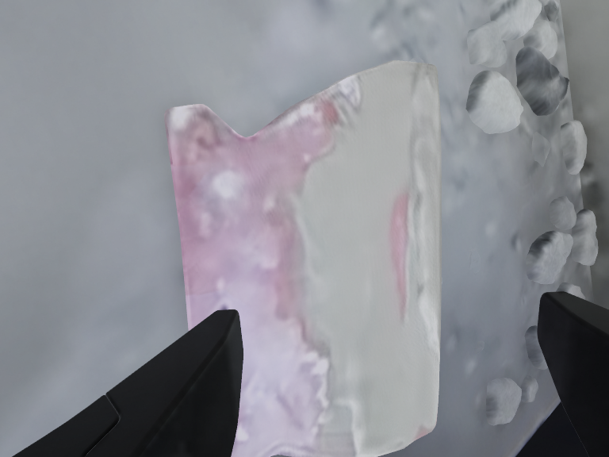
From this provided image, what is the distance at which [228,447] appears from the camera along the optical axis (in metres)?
0.097

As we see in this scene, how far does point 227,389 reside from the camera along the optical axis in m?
0.097

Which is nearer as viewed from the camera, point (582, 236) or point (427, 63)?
point (427, 63)

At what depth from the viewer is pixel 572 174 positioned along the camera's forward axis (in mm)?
348

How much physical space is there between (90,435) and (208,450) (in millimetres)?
23

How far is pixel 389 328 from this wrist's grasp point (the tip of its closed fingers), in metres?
0.140

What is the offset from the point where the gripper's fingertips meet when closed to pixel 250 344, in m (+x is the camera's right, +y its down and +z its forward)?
(-0.035, 0.021, 0.093)

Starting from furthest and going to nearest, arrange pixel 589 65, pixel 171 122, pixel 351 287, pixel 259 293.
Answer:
pixel 589 65 → pixel 351 287 → pixel 259 293 → pixel 171 122

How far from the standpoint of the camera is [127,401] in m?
0.076

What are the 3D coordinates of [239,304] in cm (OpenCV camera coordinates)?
(-2.2, 2.6, 20.1)

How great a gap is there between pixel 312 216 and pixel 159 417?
0.149 metres

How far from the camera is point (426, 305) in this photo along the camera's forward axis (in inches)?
10.36

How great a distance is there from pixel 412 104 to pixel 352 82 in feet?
0.117

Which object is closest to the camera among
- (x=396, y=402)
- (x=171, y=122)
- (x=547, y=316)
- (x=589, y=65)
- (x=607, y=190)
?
(x=547, y=316)

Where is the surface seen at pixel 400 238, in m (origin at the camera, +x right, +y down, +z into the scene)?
(0.041, 0.004, 0.248)

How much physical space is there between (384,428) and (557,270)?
14.7cm

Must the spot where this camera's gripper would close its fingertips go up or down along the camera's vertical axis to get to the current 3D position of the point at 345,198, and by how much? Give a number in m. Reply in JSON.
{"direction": "up", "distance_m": 0.030}

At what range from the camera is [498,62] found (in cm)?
28.1

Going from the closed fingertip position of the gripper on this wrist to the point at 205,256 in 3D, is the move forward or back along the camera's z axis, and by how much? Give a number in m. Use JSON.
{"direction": "forward", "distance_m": 0.080}

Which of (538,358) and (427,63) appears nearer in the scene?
(427,63)

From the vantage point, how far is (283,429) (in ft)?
0.715

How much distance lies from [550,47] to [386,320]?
175 millimetres

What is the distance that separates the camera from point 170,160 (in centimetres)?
18.4

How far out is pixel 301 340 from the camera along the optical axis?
0.718ft

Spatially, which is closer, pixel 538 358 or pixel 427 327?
pixel 427 327

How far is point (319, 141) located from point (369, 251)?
51 mm

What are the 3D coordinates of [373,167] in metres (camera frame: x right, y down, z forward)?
(0.027, -0.025, 0.234)
